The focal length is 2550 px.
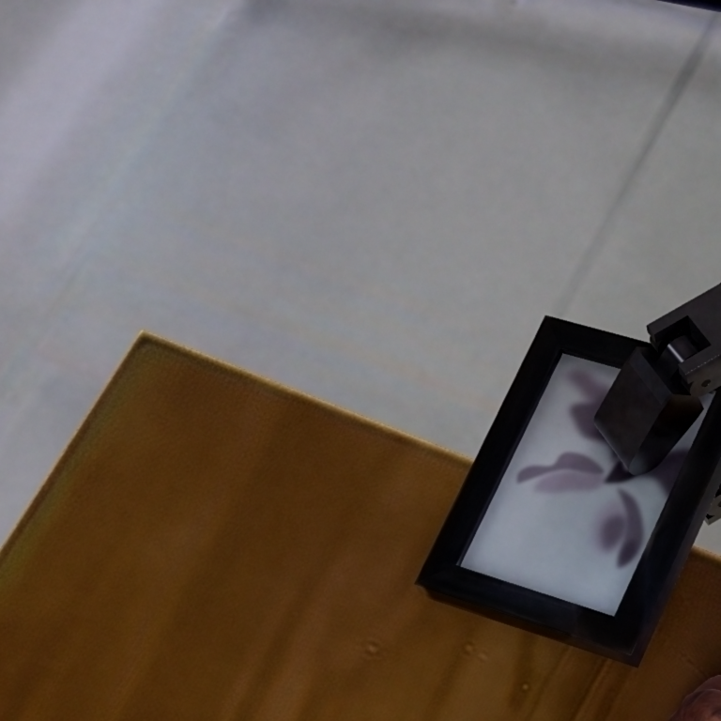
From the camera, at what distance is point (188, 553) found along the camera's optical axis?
133.2 cm

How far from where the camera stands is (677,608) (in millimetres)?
1275

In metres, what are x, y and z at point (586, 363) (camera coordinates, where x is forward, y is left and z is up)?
(1.261, -0.111, -0.002)

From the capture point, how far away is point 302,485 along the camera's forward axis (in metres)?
1.343

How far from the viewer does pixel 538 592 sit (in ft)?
3.937

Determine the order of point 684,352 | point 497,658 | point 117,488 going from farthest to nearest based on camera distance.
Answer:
point 117,488 → point 497,658 → point 684,352

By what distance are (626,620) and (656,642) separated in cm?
9.4

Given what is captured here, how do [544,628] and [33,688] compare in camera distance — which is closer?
[544,628]

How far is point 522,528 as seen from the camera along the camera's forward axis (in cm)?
122.6

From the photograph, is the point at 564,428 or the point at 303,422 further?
the point at 303,422

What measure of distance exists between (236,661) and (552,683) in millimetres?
161

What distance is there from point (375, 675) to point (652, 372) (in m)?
0.218

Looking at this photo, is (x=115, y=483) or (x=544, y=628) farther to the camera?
(x=115, y=483)

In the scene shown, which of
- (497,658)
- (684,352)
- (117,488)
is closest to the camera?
(684,352)

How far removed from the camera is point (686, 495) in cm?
120.2

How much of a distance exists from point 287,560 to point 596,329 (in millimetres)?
203

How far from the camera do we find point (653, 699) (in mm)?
1251

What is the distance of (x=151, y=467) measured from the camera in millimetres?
1363

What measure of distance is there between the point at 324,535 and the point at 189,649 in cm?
9.2

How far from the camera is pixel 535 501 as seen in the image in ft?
4.038

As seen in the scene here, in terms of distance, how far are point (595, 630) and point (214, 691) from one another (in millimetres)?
215

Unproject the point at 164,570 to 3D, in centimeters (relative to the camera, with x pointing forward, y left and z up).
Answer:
(132.8, 10.2, -10.9)

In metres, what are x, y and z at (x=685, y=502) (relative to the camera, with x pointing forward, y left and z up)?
(1.200, -0.153, -0.067)
